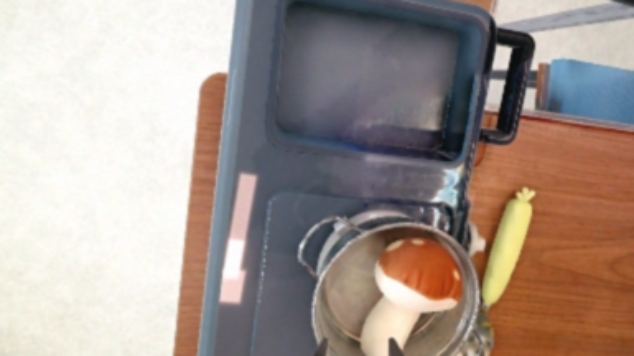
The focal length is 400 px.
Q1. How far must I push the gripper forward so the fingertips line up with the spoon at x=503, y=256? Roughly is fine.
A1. roughly 0.13 m

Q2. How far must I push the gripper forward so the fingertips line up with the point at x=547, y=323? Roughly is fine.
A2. roughly 0.17 m

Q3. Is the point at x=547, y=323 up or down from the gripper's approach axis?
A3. down

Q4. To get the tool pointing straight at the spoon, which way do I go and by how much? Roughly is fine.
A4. right: 0.12 m / up: 0.01 m

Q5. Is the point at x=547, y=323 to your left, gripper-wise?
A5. no

